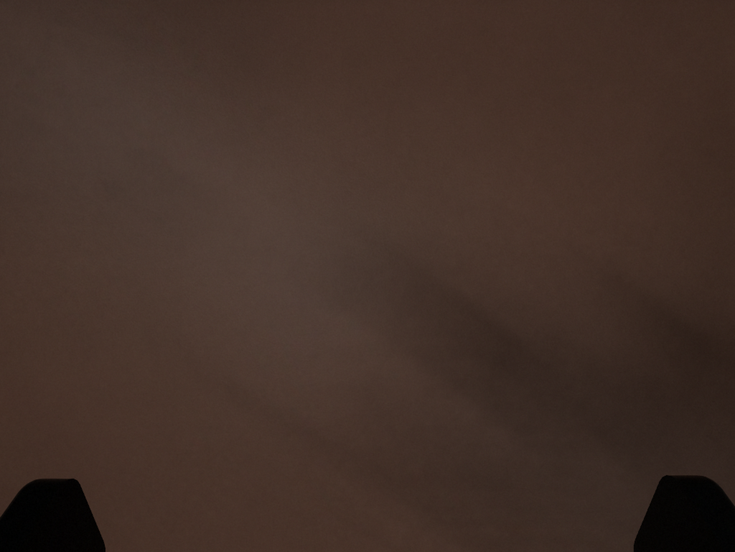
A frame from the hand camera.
What distance separates the spot at pixel [176, 324] from the camera? No need to be exact. Roughly 28cm from the viewpoint.
What distance separates the spot at pixel [167, 332] from the camera? No need to be exact. Roughly 28cm from the viewpoint.
What distance separates the spot at pixel [547, 513] from the camera? No need to be exact. Roughly 29cm from the viewpoint.
What distance separates the spot at pixel [115, 253] from the camera? No need to be exact. Roughly 27cm from the viewpoint.
What distance separates the spot at pixel [499, 203] from the camera? No need to be exact. Roughly 26cm from the viewpoint.
What distance separates the spot at pixel [658, 331] from the camera? No need to be exact. Roughly 27cm from the viewpoint.
What distance is the spot at pixel [101, 15] from the camera at? No need to be exact. Approximately 25cm.
Please give distance of the spot at pixel [167, 332] from the spot at pixel [547, 513]. No need to be exact. Looks like 24cm.
